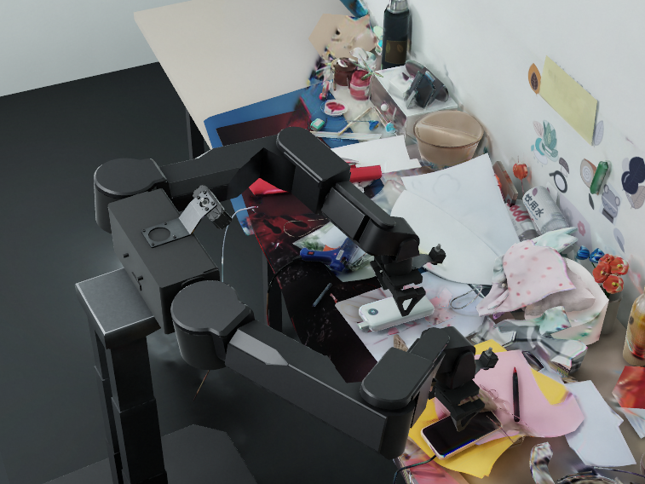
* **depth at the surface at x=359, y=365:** 251 cm
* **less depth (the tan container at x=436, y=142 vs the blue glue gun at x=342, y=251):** the blue glue gun
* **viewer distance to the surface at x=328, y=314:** 262 cm
